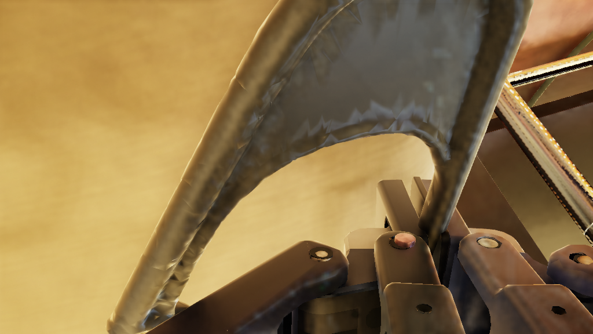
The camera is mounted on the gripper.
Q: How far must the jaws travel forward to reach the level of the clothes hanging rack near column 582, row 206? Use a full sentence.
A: Along the gripper's pointing direction, the clothes hanging rack near column 582, row 206 lies ahead of the fingertips by 20.9 centimeters.
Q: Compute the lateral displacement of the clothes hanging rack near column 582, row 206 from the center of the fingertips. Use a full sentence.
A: The lateral move that lines the hand up with the clothes hanging rack near column 582, row 206 is 16.4 centimeters right.
